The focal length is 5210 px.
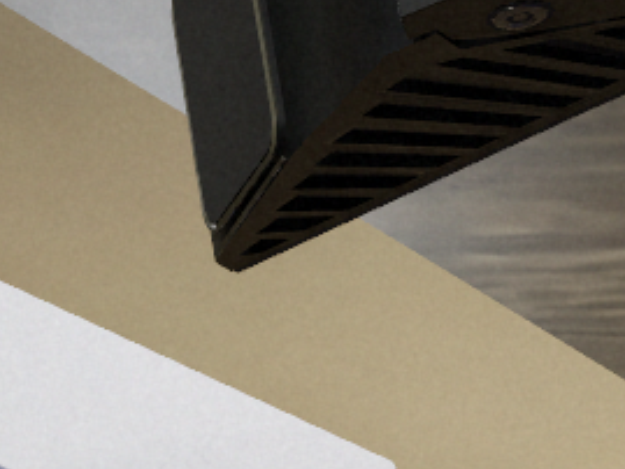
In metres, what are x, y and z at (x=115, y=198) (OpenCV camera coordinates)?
(-0.031, -0.006, 0.829)

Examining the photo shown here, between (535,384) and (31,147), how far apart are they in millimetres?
107

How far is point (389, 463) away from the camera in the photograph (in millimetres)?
743

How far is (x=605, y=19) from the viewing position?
1.420 ft

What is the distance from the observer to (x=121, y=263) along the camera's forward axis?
0.807 metres

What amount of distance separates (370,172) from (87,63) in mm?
425

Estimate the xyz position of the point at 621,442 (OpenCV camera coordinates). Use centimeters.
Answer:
(4.5, 3.1, 76.7)

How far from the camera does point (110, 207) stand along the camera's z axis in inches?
32.50

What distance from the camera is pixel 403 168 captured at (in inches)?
17.88

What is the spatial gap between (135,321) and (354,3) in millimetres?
355

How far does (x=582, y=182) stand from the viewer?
853 mm

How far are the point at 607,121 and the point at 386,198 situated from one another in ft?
1.371

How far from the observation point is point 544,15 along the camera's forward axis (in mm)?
429

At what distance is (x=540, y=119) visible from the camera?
1.474 ft

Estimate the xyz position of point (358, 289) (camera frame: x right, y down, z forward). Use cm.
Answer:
(0.7, 0.8, 80.6)

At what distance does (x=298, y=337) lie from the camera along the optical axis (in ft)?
2.588

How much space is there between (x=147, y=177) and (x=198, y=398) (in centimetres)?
8.6
